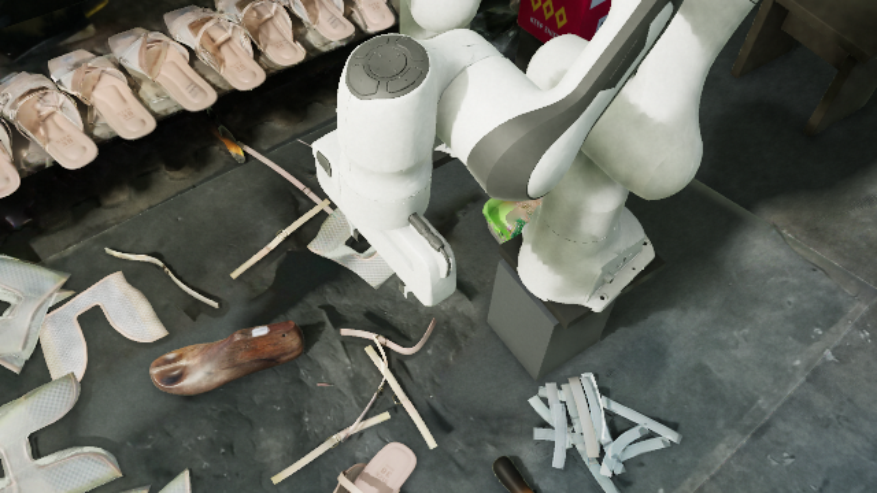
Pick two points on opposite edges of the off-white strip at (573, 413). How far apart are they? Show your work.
Physical span ≈ 8.5 cm
Edge pixels: (565, 385), (579, 433)
Apparent span = √((579 - 565)² + (433 - 385)²) = 50 px
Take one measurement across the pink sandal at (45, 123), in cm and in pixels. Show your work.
Physical span ≈ 9.5 cm
Edge pixels: (32, 140), (68, 96)
Apparent span = √((68 - 32)² + (140 - 96)²) = 57 px
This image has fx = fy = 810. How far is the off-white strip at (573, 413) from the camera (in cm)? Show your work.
Distance = focal length × physical span / apparent span = 810 × 8.5 / 50 = 137.7 cm
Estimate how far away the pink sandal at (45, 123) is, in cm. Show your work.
Distance = focal length × physical span / apparent span = 810 × 9.5 / 57 = 135.0 cm
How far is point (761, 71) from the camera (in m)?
1.873
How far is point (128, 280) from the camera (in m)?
1.445
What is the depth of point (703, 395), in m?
1.372
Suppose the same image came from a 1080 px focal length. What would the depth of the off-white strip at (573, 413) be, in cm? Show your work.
Distance = focal length × physical span / apparent span = 1080 × 8.5 / 50 = 183.6 cm
